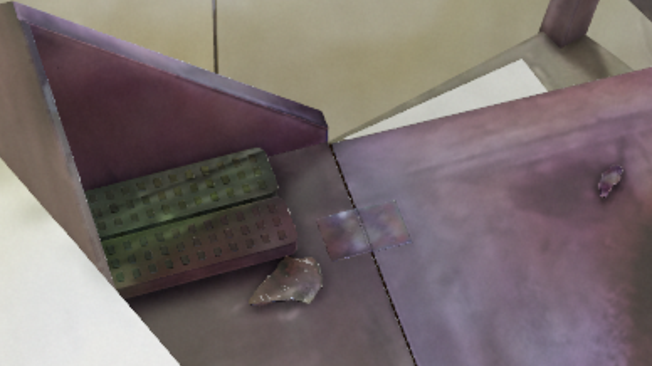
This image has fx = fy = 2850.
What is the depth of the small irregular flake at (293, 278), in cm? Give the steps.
Actual size ≈ 4.5 cm
Endpoints: (264, 280), (322, 278)
Size in pixels = sqrt((322 - 264)^2 + (280 - 278)^2) = 58 px
Distance from the camera = focal length * actual size / size in pixels = 2850 * 4.5 / 58 = 221.1 cm
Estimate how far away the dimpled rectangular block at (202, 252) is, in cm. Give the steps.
Actual size ≈ 4.8 cm
Endpoints: (193, 218), (209, 276)
Size in pixels = sqrt((209 - 193)^2 + (276 - 218)^2) = 60 px
Distance from the camera = focal length * actual size / size in pixels = 2850 * 4.8 / 60 = 228.0 cm
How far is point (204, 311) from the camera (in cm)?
219.6
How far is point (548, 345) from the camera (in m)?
2.191
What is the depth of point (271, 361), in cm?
217.2
